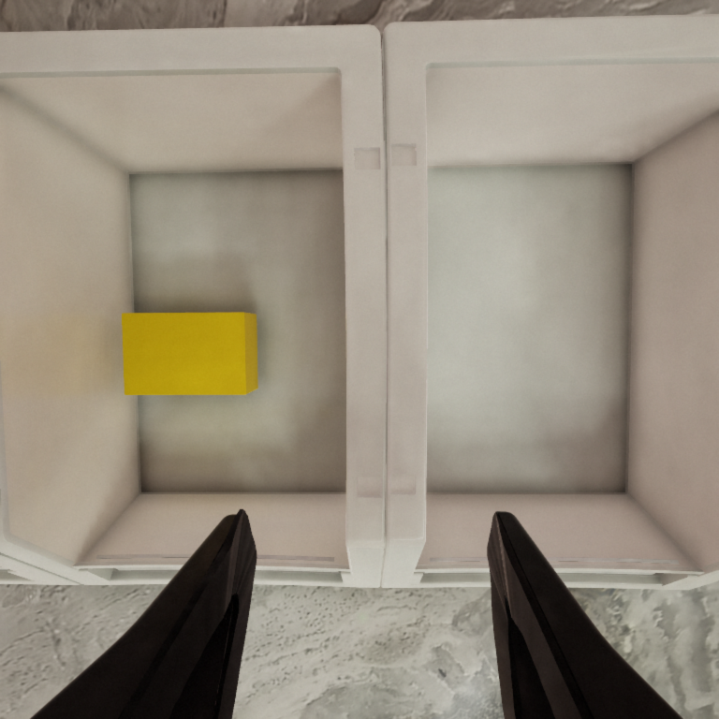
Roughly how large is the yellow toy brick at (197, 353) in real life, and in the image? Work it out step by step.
Actual span ≈ 5.1 cm
Endpoints: (122, 354), (257, 353)
Apparent span = √((257 − 122)² + (354 − 353)²) = 135 px
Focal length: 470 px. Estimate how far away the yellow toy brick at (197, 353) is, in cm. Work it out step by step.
Depth = focal length × actual span ÷ apparent span = 470 × 5.1 ÷ 135 = 17.8 cm
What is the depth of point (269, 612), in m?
0.216
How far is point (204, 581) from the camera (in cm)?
7.8
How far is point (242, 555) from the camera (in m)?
0.098
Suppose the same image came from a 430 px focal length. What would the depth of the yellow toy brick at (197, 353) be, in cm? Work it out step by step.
Depth = focal length × actual span ÷ apparent span = 430 × 5.1 ÷ 135 = 16.2 cm
